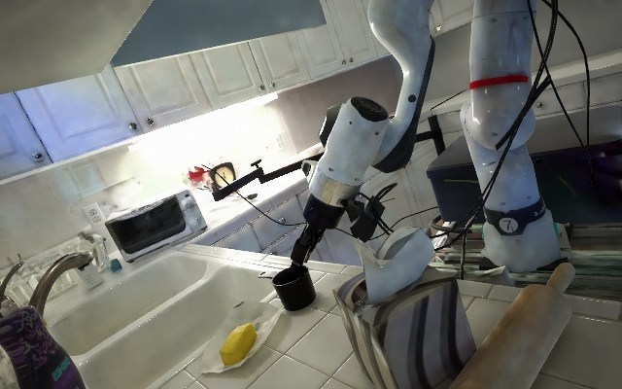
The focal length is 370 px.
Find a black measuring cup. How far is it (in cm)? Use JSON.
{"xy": [301, 284], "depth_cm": 69.8}
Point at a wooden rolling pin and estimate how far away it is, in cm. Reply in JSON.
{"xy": [495, 358], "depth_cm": 37.6}
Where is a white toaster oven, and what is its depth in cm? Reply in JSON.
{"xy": [149, 217], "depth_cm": 152.9}
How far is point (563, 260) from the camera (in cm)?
78.4
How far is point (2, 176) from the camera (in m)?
1.374
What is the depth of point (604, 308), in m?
0.458
